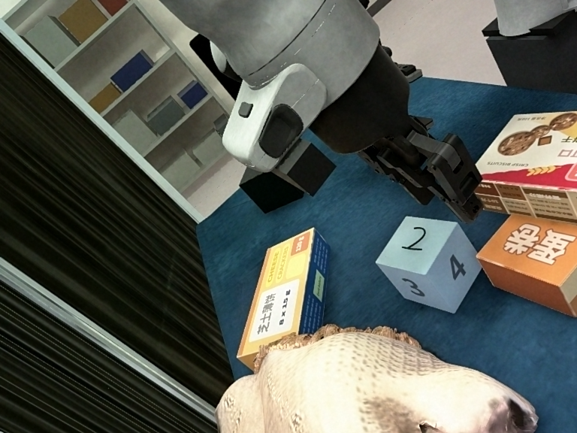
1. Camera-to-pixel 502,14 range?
78.3cm
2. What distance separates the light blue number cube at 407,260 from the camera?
46.6cm
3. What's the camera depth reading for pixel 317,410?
32.8cm
